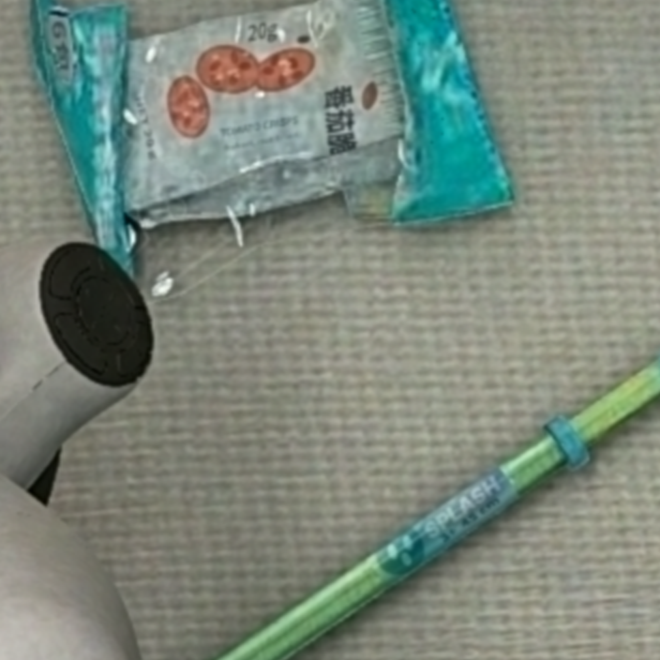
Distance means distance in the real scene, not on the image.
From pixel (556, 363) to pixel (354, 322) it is 0.1 metres.
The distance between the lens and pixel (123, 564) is 2.0 metres.
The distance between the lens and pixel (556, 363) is 2.0 metres.
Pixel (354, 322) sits 2.0 metres from the camera.
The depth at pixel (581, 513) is 2.0 metres.
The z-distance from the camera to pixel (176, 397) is 2.0 metres.
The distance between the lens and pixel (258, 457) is 2.0 metres.
